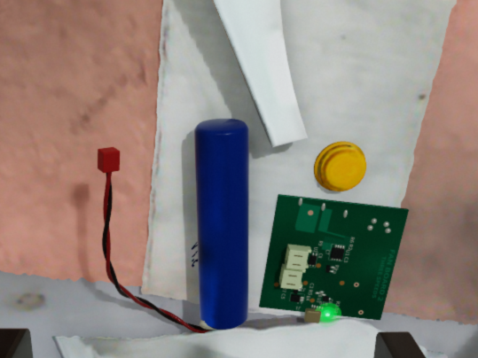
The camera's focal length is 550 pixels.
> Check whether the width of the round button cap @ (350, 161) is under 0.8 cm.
No
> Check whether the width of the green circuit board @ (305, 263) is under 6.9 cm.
Yes
